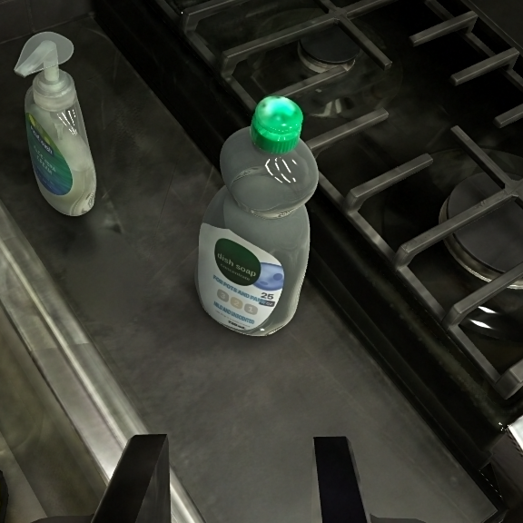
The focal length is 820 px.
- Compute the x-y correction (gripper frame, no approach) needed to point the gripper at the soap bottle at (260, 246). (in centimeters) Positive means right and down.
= -0.7, 3.2
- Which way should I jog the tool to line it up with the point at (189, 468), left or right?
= left
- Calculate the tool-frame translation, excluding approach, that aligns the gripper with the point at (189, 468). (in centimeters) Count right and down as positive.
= -6.0, 19.8
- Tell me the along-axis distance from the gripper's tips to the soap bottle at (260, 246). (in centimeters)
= 39.2
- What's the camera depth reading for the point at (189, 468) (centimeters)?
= 59.1
